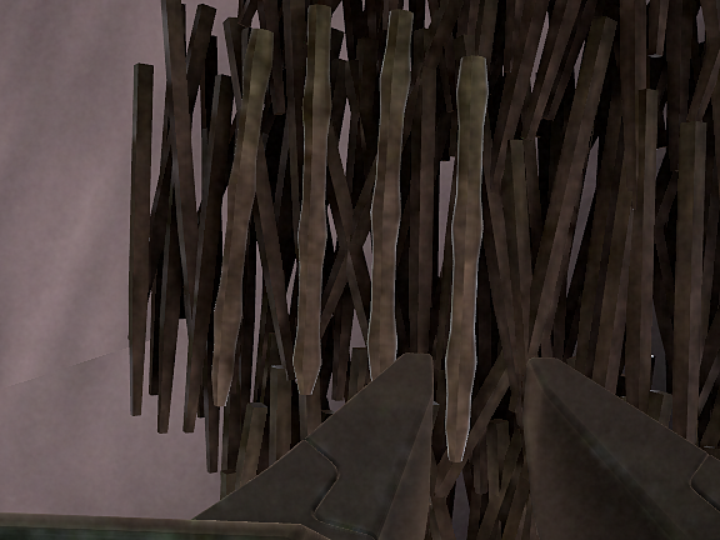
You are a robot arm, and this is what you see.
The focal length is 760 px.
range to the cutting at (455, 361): 15.8 centimetres
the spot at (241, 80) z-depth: 17.7 centimetres
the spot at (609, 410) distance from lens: 8.3 centimetres
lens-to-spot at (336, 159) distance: 17.2 centimetres
